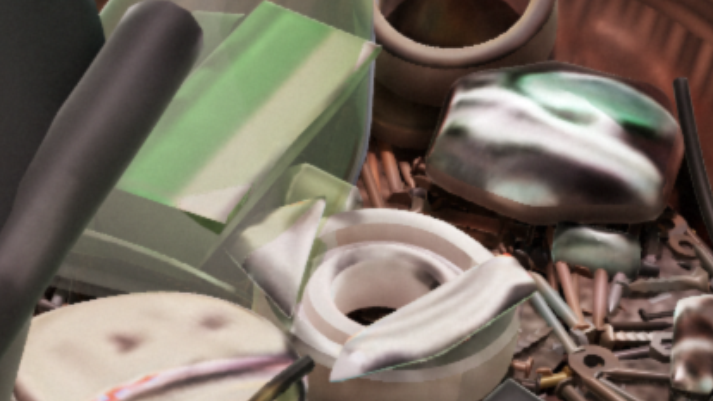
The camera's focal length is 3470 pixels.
Tell me the distance from the viewpoint to the white ring at (364, 264).
[A] 40.8 cm
[B] 67.5 cm
[C] 111.6 cm
[D] 184.6 cm
B
Tell me the distance from the viewpoint to the thin black strip at (705, 197).
[A] 42.3 cm
[B] 71.2 cm
B
Is the surface at (491, 231) at less than 39 cm from the camera?
[A] No
[B] Yes
A
how far is it the thin black strip at (705, 197) to the white ring at (364, 264)
[A] 3.8 cm
[B] 17.4 cm
[C] 8.1 cm
C
How much distance lies between the surface at (469, 381) and the surface at (223, 320), point to point?
[A] 3.1 cm
[B] 4.8 cm
[C] 2.0 cm
[D] 7.5 cm
B
Give the depth of the surface at (469, 381) relative to the camera.
[A] 65.5 cm
[B] 97.2 cm
A
Tell me the distance from the camera to the surface at (434, 231).
[A] 68.0 cm
[B] 31.7 cm
A
